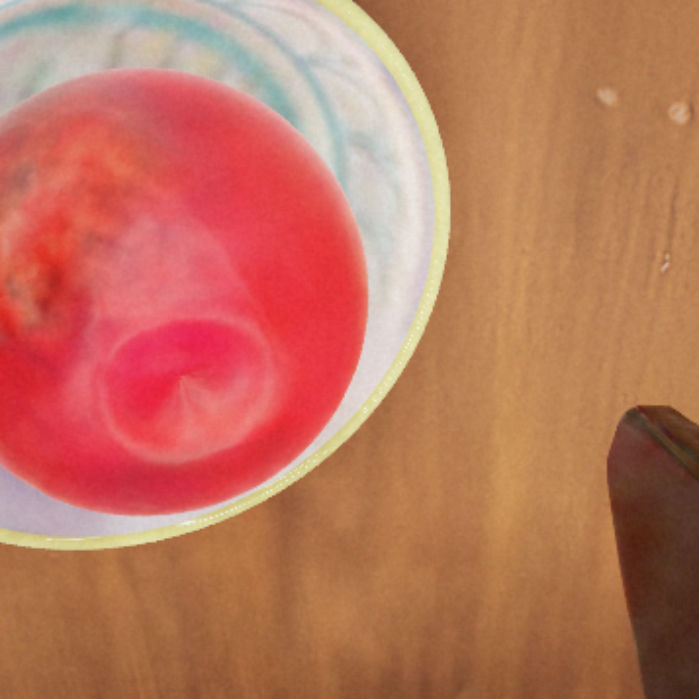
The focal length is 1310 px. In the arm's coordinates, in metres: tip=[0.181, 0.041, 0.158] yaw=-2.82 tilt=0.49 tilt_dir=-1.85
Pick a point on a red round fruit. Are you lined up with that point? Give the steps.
Red round fruit: pixel (179, 267)
Where the gripper would land: (156, 143)
Error right in the image ≈ 0.001 m
Error up in the image ≈ -0.013 m
Image right, in the arm's axes = (cos(yaw), sin(yaw)) = (cos(-2.82), sin(-2.82)) = (-0.949, -0.316)
Image up, in the arm's axes = (-sin(yaw), cos(yaw)) = (0.316, -0.949)
Move = error right × image right + error up × image up = 0.001 × (-0.949, -0.316) + (-0.013) × (0.316, -0.949) = (-0.005, 0.012) m
Target = tip + move = (0.181, 0.041) + (-0.005, 0.012) = (0.176, 0.053) m
Length of the move = √((-0.005)² + 0.012²) = 0.013 m
Lined up (within 0.02 m)? 0.013 < 0.02, so yes
